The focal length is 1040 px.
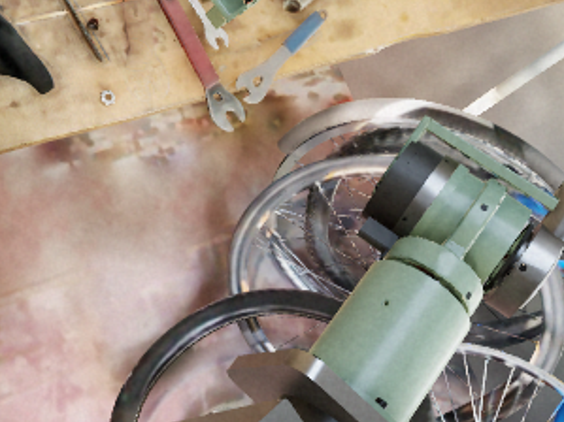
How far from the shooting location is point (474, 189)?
888 millimetres

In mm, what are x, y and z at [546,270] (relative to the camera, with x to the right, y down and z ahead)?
(209, 47, 866)

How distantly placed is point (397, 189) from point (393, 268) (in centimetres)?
7.1

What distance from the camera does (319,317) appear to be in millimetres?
1961

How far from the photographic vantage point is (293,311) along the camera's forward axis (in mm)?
1953

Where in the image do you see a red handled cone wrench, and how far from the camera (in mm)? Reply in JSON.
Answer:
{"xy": [197, 49], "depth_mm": 1244}

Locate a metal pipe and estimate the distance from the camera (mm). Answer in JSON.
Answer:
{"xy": [297, 0], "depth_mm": 1357}

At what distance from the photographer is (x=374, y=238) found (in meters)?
0.895

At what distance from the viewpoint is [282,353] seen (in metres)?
0.786

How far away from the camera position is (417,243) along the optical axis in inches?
34.18

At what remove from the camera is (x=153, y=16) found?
1233mm

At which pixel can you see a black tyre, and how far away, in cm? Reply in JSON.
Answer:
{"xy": [217, 317], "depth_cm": 192.2}

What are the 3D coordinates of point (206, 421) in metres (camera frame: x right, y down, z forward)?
(-0.057, 0.156, 0.780)

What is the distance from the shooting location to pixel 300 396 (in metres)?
0.799
